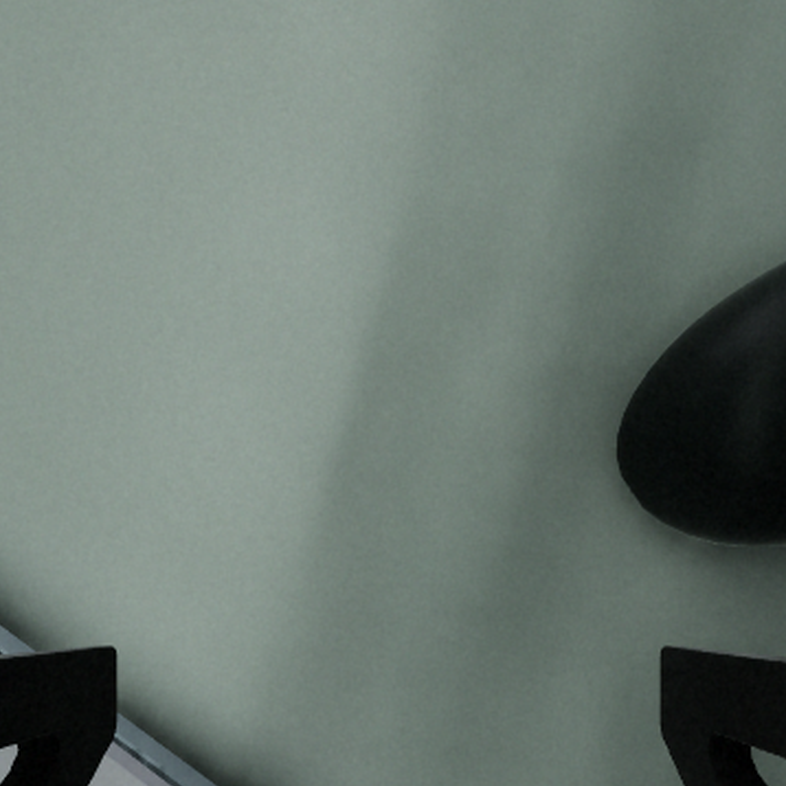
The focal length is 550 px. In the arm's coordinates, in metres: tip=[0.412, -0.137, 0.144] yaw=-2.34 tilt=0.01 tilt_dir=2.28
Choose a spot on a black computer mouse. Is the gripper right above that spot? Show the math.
Black computer mouse: at (751, 413)
Going straight down, the gripper lands at: (398, 562)
Offset right in the picture: about 0.078 m
Offset up in the picture: about 0.042 m
Picture right, in the arm's axes = (cos(yaw), sin(yaw)) = (cos(-2.34), sin(-2.34)) = (-0.696, -0.718)
Picture up, in the arm's axes = (-sin(yaw), cos(yaw)) = (0.718, -0.696)
Move = offset right * picture right + offset up * picture up = 0.078 * (-0.696, -0.718) + 0.042 * (0.718, -0.696) = (-0.024, -0.085) m
Goal = tip + move = (0.412, -0.137) + (-0.024, -0.085) = (0.388, -0.222) m
Length of the move = sqrt((-0.024)^2 + (-0.085)^2) = 0.088 m
Lined up (within 0.02 m)? 0.088 >= 0.02, so no
